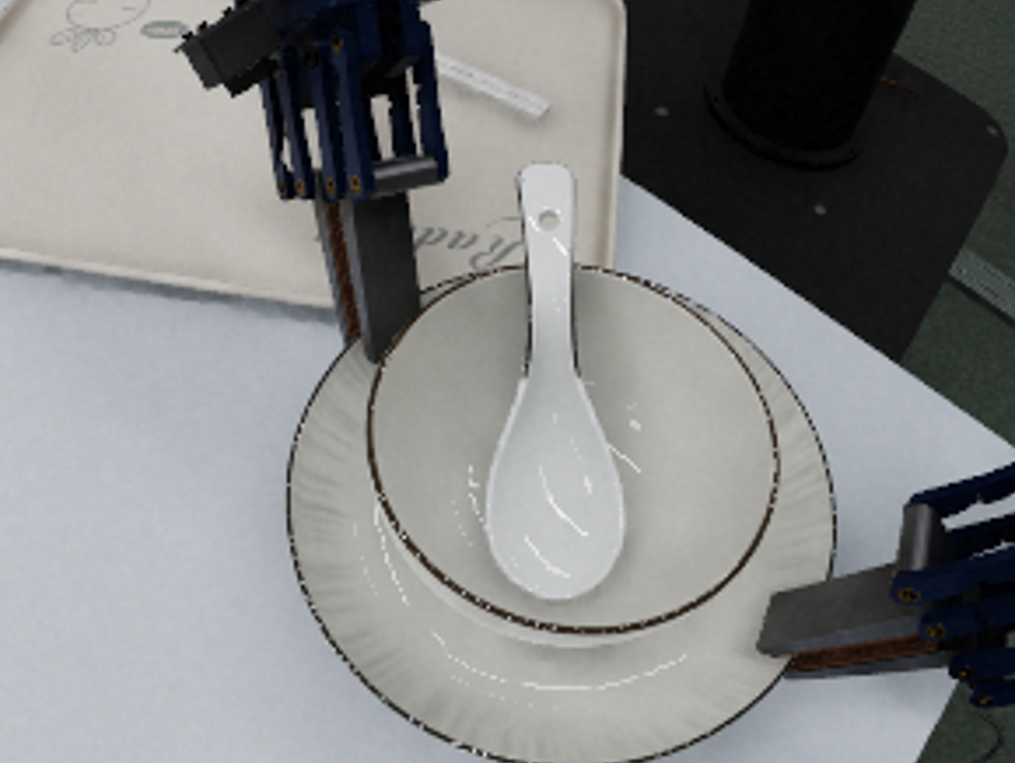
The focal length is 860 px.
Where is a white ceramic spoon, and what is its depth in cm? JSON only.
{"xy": [575, 544], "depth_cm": 26.2}
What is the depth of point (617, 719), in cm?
24.4
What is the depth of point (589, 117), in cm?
44.0
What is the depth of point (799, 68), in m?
0.787
